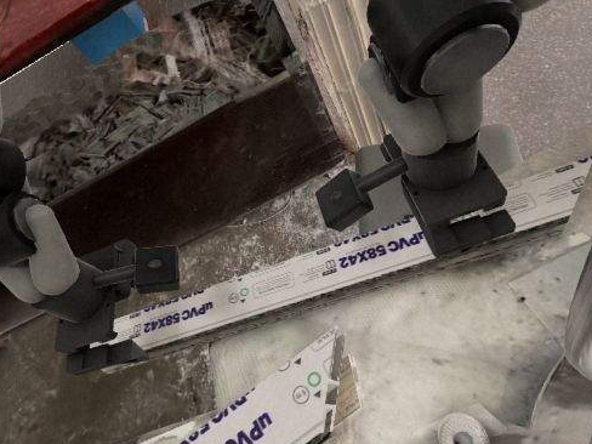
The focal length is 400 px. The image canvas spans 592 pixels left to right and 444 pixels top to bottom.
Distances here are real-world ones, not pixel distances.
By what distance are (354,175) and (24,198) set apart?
0.950 ft

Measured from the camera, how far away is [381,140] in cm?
149.1

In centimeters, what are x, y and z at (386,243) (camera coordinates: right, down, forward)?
(10.4, 2.4, 47.2)

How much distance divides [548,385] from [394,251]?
179 millimetres

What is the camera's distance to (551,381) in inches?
14.32

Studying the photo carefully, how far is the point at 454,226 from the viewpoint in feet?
1.128

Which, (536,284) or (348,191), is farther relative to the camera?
(536,284)

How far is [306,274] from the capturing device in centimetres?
48.5

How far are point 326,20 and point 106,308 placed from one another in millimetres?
898

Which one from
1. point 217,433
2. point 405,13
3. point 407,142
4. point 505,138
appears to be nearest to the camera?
point 405,13

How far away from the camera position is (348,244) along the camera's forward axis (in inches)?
19.13

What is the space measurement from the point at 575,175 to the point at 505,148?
81.5 cm

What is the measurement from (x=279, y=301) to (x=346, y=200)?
188 mm

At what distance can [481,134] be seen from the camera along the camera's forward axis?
1220 millimetres

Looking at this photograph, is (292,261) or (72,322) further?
(292,261)

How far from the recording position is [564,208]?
429mm

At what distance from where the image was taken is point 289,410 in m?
0.318

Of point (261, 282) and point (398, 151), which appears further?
point (261, 282)

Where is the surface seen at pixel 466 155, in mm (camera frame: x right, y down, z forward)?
(126, -50, 304)

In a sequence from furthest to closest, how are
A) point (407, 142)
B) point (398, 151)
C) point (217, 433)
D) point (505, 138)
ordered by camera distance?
point (505, 138) > point (398, 151) > point (217, 433) > point (407, 142)

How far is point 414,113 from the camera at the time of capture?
11.22 inches

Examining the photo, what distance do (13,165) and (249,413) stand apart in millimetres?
288

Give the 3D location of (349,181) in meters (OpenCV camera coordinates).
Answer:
(0.046, -0.036, 0.348)
